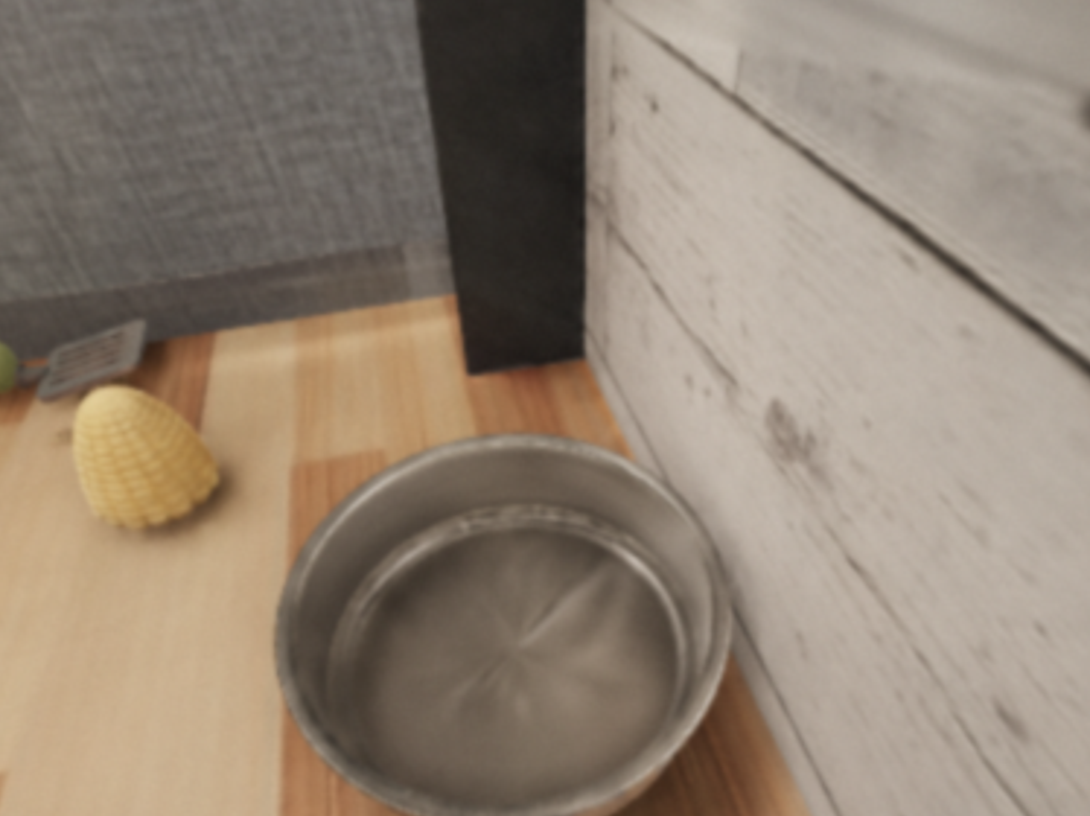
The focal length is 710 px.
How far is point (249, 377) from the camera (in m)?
0.266
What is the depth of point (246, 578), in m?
0.199
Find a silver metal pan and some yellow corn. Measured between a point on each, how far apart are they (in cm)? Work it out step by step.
Silver metal pan: pixel (505, 654), depth: about 17.9 cm
Yellow corn: pixel (129, 426), depth: about 19.7 cm
Offset in the image plane: about 12.1 cm
Depth offset = 19.7 - 17.9 = 1.8 cm
Distance = sqrt(offset in the image plane^2 + depth offset^2) = sqrt(12.1^2 + 1.8^2) = 12.2 cm
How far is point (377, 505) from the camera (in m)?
0.186
